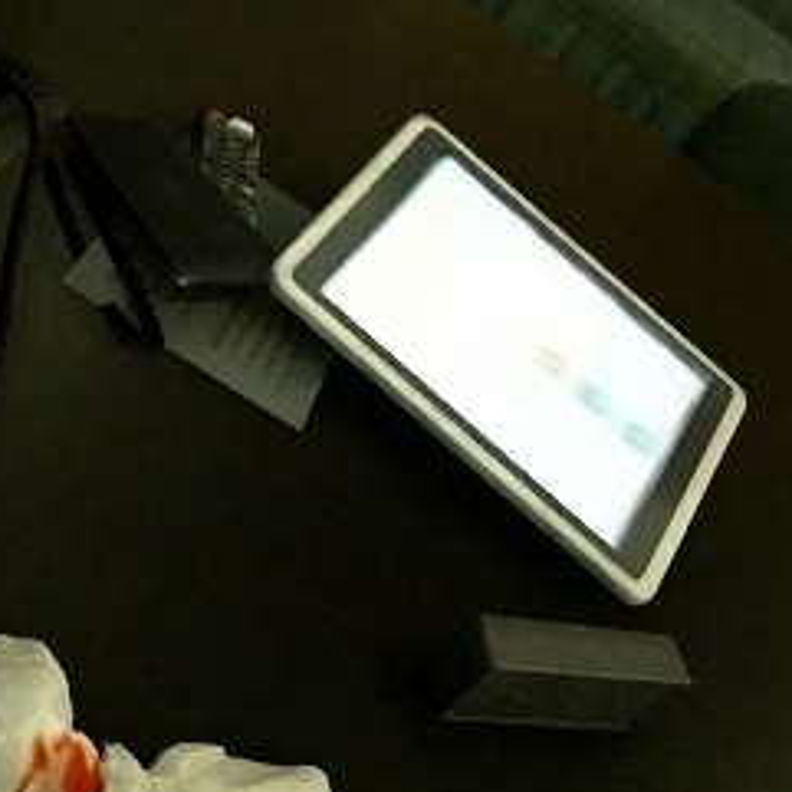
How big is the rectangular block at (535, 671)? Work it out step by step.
True size: about 13.4 cm
Endpoints: (421, 665), (689, 680)
Size in the image = sqrt((689 - 421)^2 + (680 - 665)^2) = 268 px
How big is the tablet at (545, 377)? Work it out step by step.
True size: about 27.3 cm
Endpoints: (336, 194), (696, 509)
Size in the image = sqrt((696 - 336)^2 + (509 - 194)^2) = 478 px
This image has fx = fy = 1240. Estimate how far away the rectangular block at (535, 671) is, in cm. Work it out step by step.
Depth = focal length * true size / size in the image = 1240 * 13.4 / 268 = 62.0 cm
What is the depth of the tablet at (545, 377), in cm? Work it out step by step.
Depth = focal length * true size / size in the image = 1240 * 27.3 / 478 = 70.8 cm
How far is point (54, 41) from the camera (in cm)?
76.4
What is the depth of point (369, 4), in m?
1.05
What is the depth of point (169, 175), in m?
0.70
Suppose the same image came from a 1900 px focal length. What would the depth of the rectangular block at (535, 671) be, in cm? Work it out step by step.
Depth = focal length * true size / size in the image = 1900 * 13.4 / 268 = 95.0 cm
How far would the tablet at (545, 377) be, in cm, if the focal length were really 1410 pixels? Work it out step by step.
Depth = focal length * true size / size in the image = 1410 * 27.3 / 478 = 80.5 cm
